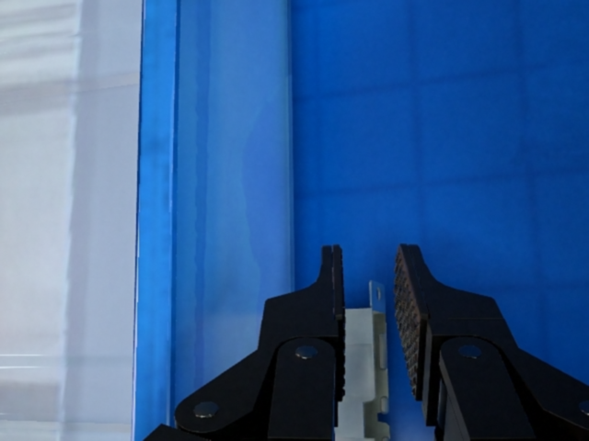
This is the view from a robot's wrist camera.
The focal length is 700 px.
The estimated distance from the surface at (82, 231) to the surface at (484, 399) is 186 millimetres.
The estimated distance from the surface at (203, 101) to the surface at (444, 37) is 87 millimetres.
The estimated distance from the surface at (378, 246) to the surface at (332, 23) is 77 millimetres.
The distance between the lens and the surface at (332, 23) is 230 millimetres.
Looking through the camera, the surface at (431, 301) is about 138 millimetres away.
